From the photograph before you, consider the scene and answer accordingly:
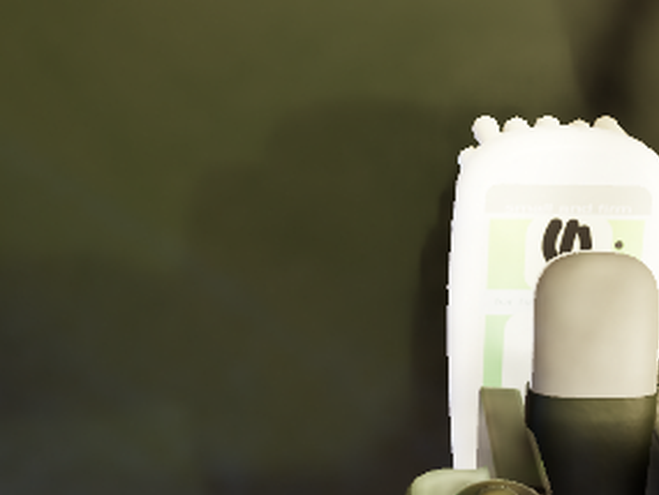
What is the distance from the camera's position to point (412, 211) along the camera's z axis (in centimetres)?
22.7

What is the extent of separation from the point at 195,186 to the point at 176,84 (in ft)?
0.07

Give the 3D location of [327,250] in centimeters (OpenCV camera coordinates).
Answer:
(0.0, 0.1, 23.1)

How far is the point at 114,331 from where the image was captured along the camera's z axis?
0.24 metres

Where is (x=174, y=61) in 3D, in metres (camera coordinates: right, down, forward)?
(-0.032, -0.039, 0.224)

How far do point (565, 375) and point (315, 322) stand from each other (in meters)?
0.10

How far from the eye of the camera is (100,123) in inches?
9.03

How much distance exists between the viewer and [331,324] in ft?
0.77

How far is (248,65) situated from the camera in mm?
223

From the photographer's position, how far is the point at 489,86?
0.717 feet

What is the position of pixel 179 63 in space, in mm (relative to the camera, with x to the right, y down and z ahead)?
(-31, -39, 224)

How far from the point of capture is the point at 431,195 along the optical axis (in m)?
0.23

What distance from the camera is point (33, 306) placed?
0.24 meters

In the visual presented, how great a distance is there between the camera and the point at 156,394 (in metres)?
0.24
